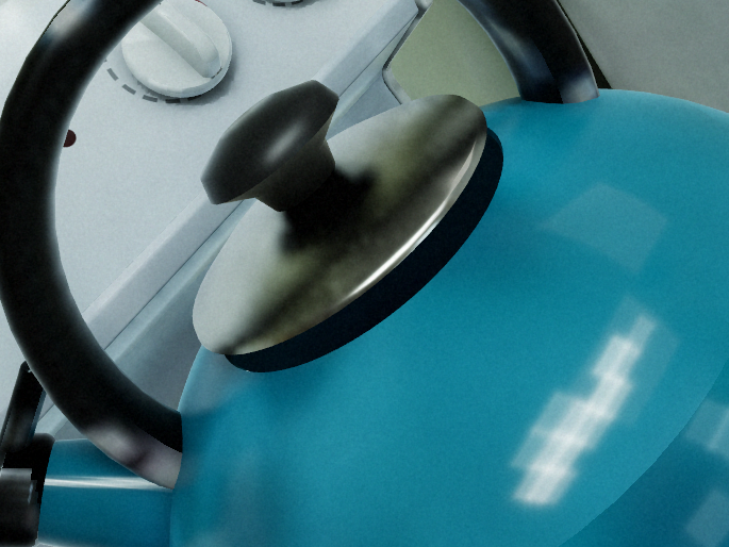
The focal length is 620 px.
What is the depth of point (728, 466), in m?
0.088
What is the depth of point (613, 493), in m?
0.089
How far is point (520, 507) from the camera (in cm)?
9.2
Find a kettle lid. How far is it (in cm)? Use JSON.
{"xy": [381, 186], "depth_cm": 13.3}
